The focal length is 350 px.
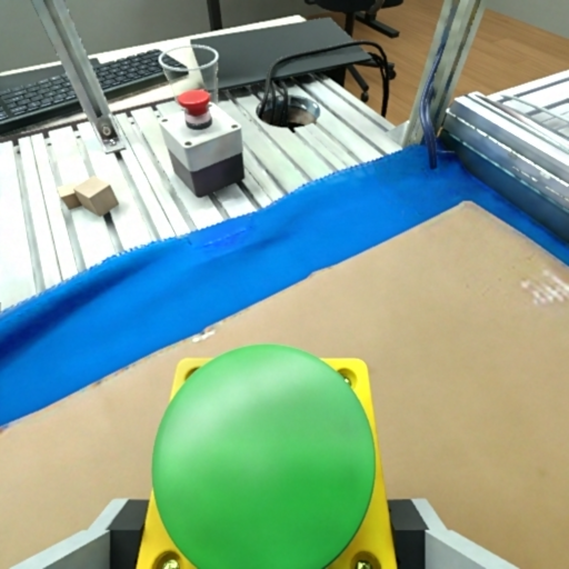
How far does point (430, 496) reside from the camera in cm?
23.3

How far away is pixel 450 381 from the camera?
0.279m

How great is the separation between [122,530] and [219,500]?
36 millimetres

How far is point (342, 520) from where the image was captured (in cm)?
8.3

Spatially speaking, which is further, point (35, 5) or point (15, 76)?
point (15, 76)

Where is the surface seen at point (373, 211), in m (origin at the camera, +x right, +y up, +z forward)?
(0.104, 0.085, 0.409)

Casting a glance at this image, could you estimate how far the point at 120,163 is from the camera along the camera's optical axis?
0.481m

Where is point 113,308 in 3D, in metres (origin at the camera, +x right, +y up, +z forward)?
(-0.159, -0.022, 0.329)

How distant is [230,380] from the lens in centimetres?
10.1

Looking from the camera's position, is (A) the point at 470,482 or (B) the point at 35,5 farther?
(B) the point at 35,5

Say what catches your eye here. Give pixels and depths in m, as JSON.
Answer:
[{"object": "smallest wooden cube", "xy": [73, 200], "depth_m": 0.406}, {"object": "emergency stop button", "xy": [209, 132], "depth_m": 0.386}]

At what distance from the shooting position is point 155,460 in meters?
0.092

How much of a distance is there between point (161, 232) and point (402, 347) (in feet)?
0.909

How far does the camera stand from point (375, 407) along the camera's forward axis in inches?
10.51

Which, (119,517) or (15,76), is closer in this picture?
(119,517)

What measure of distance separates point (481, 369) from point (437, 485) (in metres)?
0.100

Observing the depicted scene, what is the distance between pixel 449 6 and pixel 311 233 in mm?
267

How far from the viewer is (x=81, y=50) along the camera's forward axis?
412 millimetres
